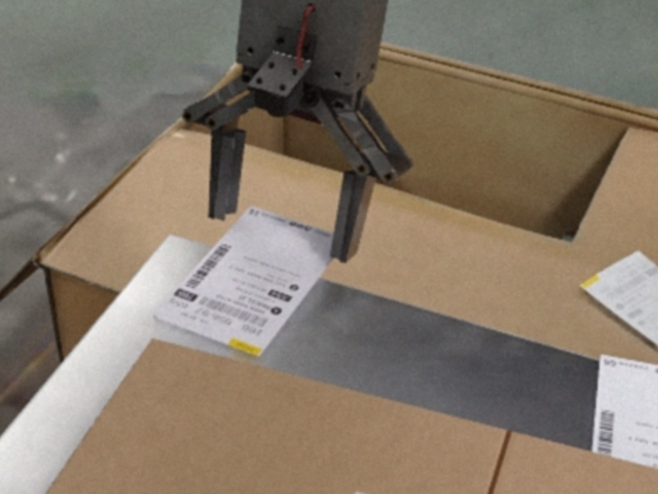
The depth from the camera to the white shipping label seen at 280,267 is 30.3 in.
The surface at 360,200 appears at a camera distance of 29.2 in.
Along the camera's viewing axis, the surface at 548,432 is 26.3 in out.
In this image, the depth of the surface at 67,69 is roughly 95.0 in.
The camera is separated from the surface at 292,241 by 31.1 in.
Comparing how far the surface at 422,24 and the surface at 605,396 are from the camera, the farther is the surface at 422,24.
